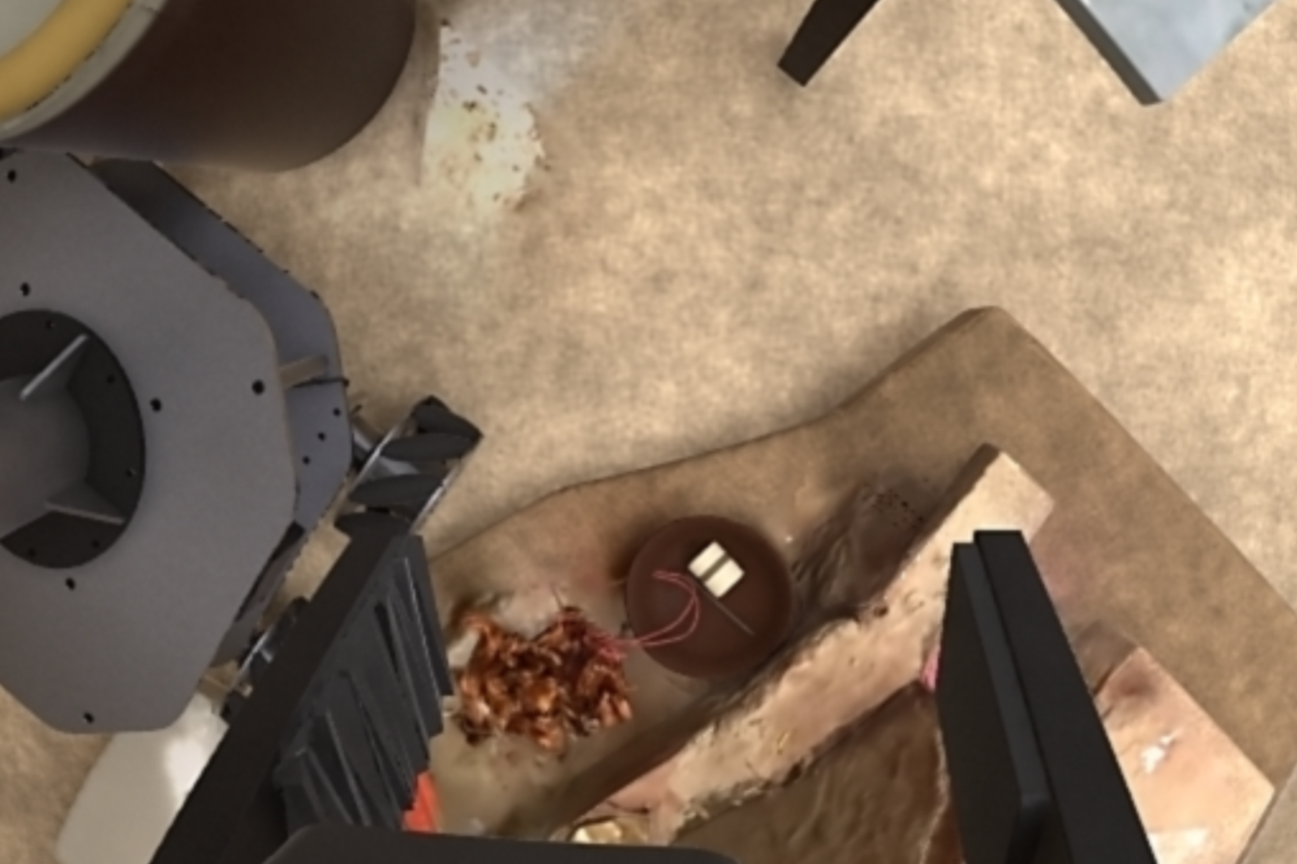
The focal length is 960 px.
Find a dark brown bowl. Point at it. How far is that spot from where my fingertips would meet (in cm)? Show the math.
Where the fingertips would meet: pixel (683, 620), depth ≈ 13.1 cm
Dark brown bowl: pixel (773, 610), depth ≈ 101.0 cm
Ahead = object depth - fingertip depth = 101.0 - 13.1 = 87.9 cm
Right of the fingertips ≈ 0.9 cm
Down from the fingertips ≈ 10.0 cm
Distance = √(ahead² + right² + down²) = √(87.9² + 0.9² + 10.0²) = 88.5 cm
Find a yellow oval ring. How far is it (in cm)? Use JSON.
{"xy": [59, 36], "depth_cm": 40.9}
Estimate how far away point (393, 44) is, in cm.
90.4
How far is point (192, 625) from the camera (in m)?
0.786
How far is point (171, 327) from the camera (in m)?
0.715
